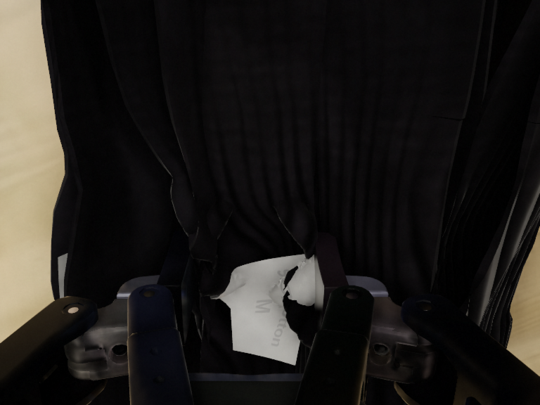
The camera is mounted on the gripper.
distance camera to point <403, 370> (millimetres) = 142
distance camera to point <98, 301> (millimetres) = 178
distance camera to point <164, 199> (millimetres) = 188
distance camera to point <334, 37> (millimetres) = 156
distance camera to point <104, 330> (millimetres) = 139
distance camera to point <56, 297> (millimetres) = 194
